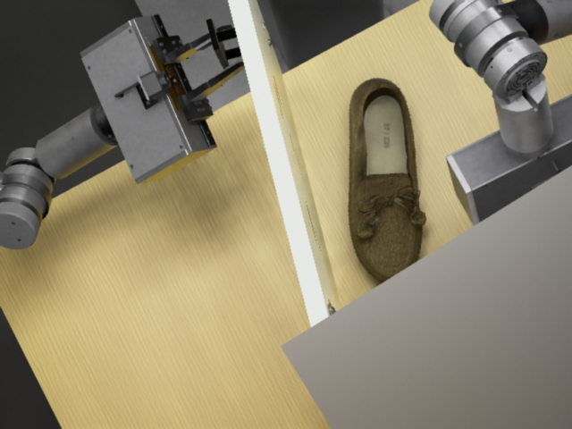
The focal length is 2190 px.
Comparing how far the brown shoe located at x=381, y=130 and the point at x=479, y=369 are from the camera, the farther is the brown shoe located at x=381, y=130.
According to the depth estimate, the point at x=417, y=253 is 2.60 m from the camera.
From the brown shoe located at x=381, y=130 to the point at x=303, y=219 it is 0.90 m.
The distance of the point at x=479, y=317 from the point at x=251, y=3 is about 0.37 m.
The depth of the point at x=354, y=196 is 2.60 m.
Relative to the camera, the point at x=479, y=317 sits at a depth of 1.69 m.
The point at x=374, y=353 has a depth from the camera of 1.69 m.
